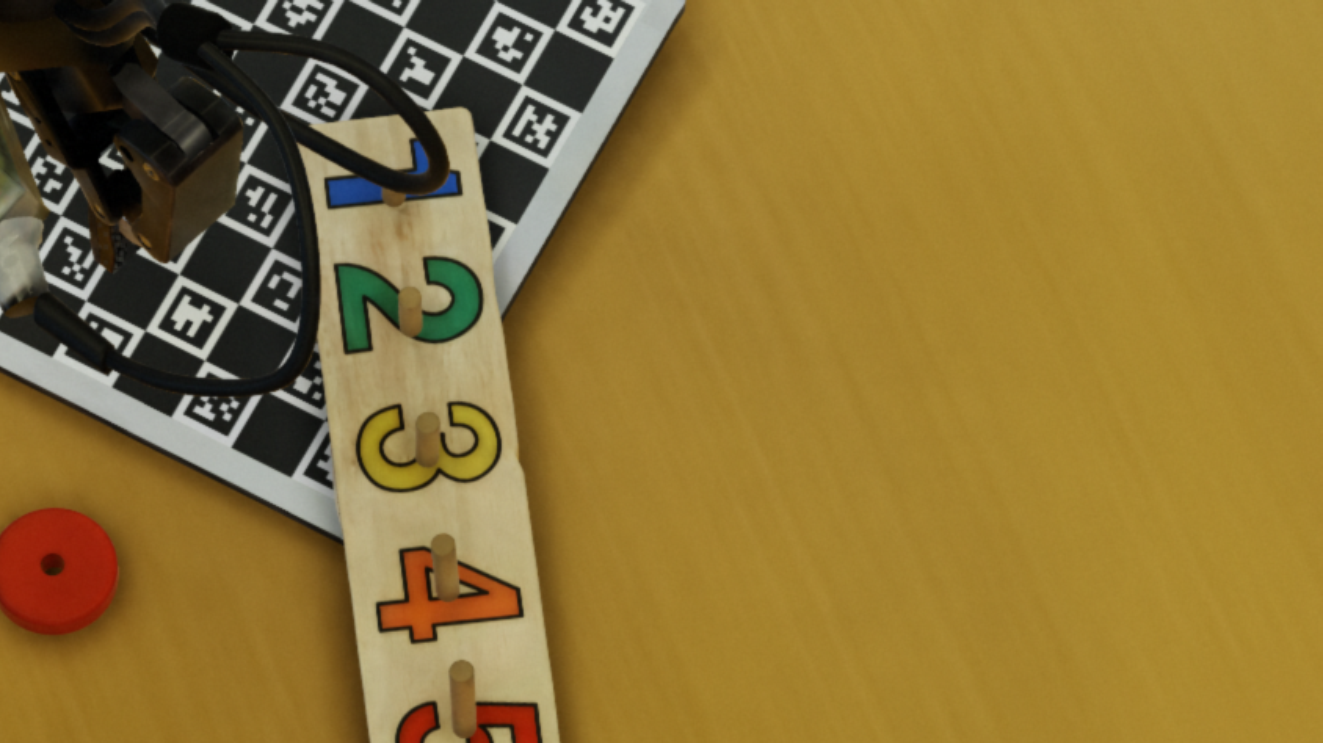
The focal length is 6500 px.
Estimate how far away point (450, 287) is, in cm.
188.4
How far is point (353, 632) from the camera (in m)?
1.868
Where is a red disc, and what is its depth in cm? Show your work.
Location: (39, 540)
Opposite edges: (54, 507), (54, 634)
Apparent size = 634 - 507 = 127 px
Physical size ≈ 3.8 cm
Depth = focal length · physical size / apparent size = 6500 · 3.8 / 127 = 194.5 cm
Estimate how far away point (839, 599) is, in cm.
187.3
